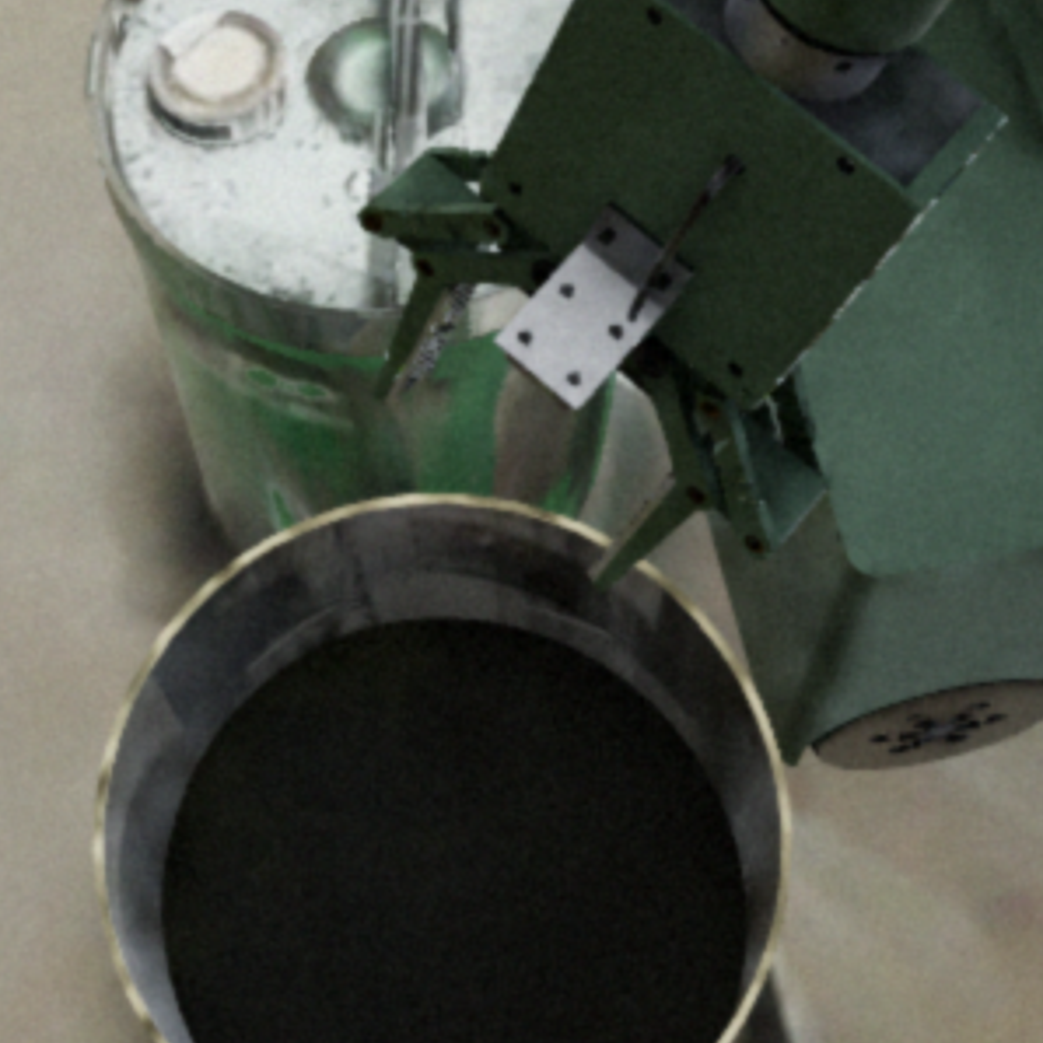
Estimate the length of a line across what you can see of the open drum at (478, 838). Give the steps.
Physical span ≈ 31.0 cm
Edge pixels: (95, 838), (790, 838)
Apparent span = 790 - 95 = 695 px
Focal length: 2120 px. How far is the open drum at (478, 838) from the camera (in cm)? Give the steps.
Distance = focal length * physical span / apparent span = 2120 * 31.0 / 695 = 94.6 cm
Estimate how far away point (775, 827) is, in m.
0.914
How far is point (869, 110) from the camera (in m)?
0.470
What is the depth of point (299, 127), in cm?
98.3
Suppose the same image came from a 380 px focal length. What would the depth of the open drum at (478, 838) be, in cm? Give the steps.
Distance = focal length * physical span / apparent span = 380 * 31.0 / 695 = 16.9 cm
